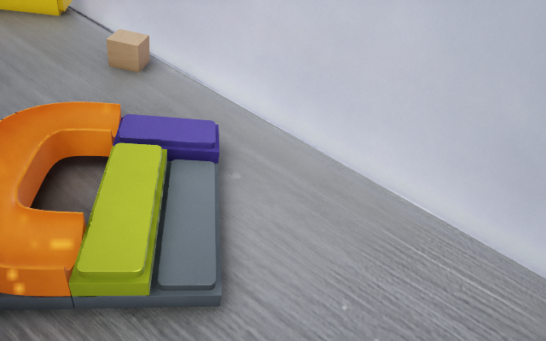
The z-distance from the camera to point (182, 60) is forty-one centimetres.
Judging by eye, the green rectangular block at (126, 230) is eighteen centimetres from the camera.
The small brown wooden block at (134, 51) has a depth from the camera of thirty-four centimetres.
From the green rectangular block at (126, 230) to the small brown wooden block at (134, 51) it is twenty-one centimetres.
Judging by eye, point (445, 150) is twenty-eight centimetres from the camera.
The depth of point (348, 45) is twenty-nine centimetres.
Point (5, 301) is at a depth of sixteen centimetres.
Depth-wise, of point (81, 251) and point (70, 145), the nearer is point (81, 251).
